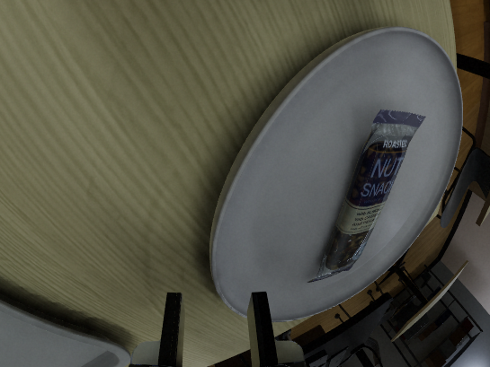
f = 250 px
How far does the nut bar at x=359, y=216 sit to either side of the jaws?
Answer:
right by 3.8 inches
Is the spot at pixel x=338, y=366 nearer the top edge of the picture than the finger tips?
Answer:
no
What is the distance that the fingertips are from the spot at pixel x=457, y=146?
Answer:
~10.3 inches
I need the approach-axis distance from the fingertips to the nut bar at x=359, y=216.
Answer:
~1.8 inches
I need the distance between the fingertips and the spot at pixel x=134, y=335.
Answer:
~5.1 inches
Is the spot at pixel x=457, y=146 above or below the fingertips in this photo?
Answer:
above
